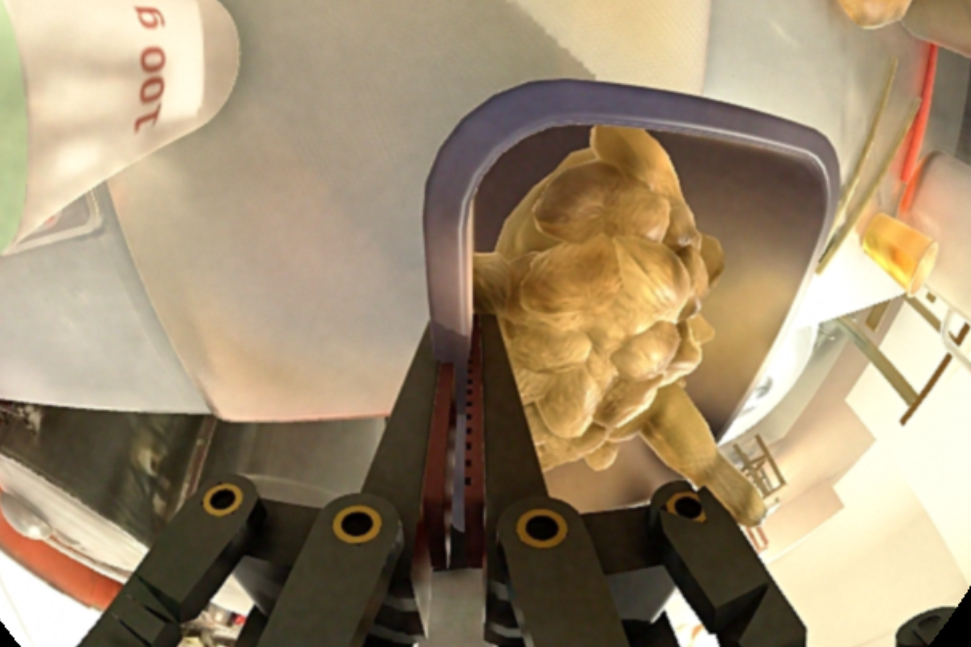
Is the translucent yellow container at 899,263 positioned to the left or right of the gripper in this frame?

right

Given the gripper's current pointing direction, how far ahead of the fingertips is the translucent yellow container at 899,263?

100 mm

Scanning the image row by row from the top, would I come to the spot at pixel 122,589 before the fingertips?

no

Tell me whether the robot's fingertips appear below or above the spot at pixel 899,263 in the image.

below

